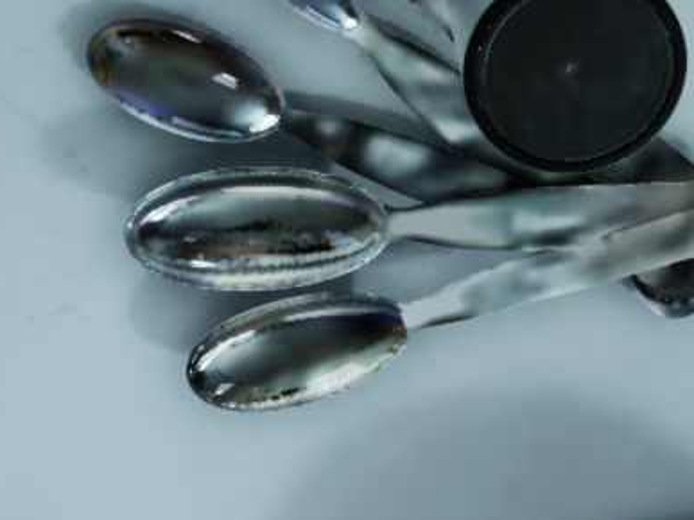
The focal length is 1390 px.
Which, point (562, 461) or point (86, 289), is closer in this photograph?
point (86, 289)

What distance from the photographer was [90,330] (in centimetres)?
31.2

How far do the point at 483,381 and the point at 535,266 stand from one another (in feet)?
0.12

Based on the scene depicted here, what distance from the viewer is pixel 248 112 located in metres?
0.28

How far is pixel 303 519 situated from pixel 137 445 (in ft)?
0.15

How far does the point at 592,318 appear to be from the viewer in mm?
310

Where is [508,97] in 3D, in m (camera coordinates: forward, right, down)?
(0.198, 0.023, -0.023)

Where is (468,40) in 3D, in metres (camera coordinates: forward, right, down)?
(0.193, 0.017, -0.031)

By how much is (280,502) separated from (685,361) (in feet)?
0.33

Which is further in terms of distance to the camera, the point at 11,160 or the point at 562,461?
the point at 562,461

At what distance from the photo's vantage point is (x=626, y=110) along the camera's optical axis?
0.651 ft

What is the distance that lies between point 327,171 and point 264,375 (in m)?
0.05

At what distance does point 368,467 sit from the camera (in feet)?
1.08

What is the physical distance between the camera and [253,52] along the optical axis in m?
0.28

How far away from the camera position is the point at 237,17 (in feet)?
0.91

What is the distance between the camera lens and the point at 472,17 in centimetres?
19.6

